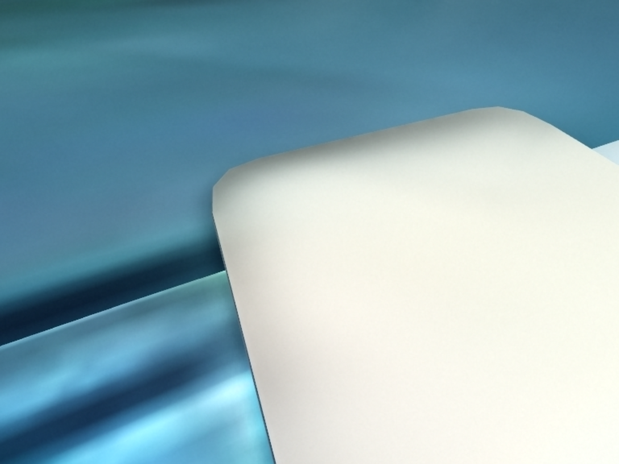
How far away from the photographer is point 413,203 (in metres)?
0.116

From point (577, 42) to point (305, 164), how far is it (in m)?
0.275

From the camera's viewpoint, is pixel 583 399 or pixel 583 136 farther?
pixel 583 136

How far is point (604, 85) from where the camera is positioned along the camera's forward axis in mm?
204

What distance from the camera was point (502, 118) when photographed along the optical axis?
151 mm

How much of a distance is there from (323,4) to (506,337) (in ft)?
1.078

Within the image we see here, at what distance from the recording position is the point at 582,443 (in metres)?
0.071

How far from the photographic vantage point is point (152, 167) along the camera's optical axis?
153 mm

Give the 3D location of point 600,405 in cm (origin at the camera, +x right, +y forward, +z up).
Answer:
(7.1, 7.6, -4.3)

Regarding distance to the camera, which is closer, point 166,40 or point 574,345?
point 574,345

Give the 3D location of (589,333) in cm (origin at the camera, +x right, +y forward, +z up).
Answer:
(7.9, 8.7, -2.8)

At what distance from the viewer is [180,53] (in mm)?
230

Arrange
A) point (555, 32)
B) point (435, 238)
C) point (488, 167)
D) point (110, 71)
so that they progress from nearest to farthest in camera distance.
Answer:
1. point (435, 238)
2. point (488, 167)
3. point (110, 71)
4. point (555, 32)

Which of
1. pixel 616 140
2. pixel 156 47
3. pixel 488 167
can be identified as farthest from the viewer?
pixel 156 47

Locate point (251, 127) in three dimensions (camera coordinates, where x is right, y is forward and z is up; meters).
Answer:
(-0.032, 0.173, 0.059)

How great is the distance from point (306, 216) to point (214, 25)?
24.2 cm

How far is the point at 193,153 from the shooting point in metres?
0.159

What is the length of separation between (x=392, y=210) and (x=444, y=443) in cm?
7.1

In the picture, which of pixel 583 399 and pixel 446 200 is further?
pixel 446 200

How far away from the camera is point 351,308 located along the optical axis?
91mm

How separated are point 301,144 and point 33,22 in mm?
287

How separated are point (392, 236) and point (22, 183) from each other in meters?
0.170

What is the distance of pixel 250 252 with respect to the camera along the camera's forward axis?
10.2 cm
